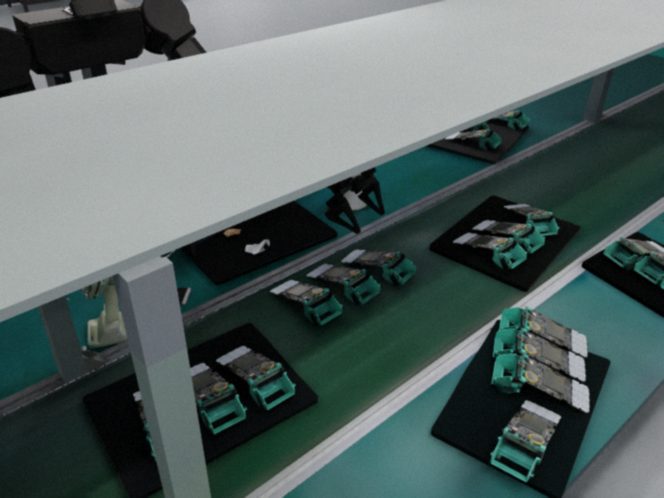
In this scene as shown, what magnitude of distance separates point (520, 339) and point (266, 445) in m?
0.520

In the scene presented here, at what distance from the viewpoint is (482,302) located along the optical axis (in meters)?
1.361

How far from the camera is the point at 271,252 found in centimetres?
148.8

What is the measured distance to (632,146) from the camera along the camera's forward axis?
2.058 metres

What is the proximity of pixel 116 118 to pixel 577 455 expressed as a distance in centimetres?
90.5

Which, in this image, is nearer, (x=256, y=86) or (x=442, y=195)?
(x=256, y=86)

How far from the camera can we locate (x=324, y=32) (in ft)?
4.077

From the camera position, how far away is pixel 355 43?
1.180 metres

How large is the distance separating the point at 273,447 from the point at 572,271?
2.822 feet

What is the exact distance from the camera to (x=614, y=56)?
1.136m

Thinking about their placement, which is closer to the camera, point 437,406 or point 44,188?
point 44,188

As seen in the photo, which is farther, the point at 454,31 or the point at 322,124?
the point at 454,31

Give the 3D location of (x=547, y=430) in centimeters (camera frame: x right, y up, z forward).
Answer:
(36.4, -30.7, 102.0)

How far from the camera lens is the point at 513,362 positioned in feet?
3.795

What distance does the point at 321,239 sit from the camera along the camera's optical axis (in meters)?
1.538

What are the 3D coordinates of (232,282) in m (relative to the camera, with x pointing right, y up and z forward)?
(-0.232, -0.077, 1.406)

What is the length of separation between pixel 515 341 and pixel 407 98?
22.15 inches
